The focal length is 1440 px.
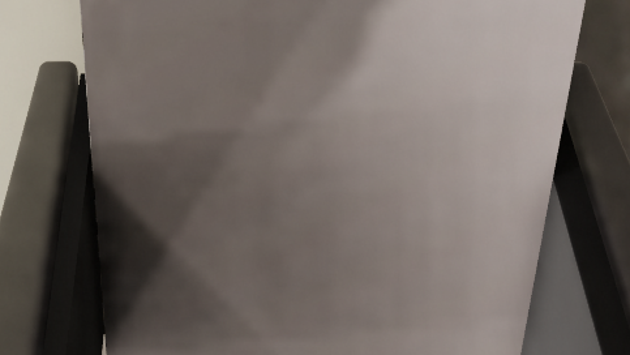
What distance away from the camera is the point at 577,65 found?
0.161m

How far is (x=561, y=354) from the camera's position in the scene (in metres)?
0.145

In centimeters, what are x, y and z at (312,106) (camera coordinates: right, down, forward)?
(0.0, -0.7, 14.2)

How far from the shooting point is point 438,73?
139 millimetres

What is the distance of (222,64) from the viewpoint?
5.44 inches

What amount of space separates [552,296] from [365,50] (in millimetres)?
33

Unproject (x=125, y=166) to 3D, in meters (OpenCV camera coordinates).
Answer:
(-0.019, -0.001, 0.147)

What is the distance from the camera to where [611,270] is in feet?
0.451

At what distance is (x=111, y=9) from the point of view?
0.134 meters

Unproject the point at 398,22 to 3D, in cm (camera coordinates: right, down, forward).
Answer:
(0.8, -1.4, 13.5)

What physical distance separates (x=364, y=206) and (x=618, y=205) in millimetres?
25

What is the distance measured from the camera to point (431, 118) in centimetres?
14.2

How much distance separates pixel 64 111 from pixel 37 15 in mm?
58

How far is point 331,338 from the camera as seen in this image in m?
0.163

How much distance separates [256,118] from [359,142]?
0.035 ft

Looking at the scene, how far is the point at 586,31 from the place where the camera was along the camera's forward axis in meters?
0.223
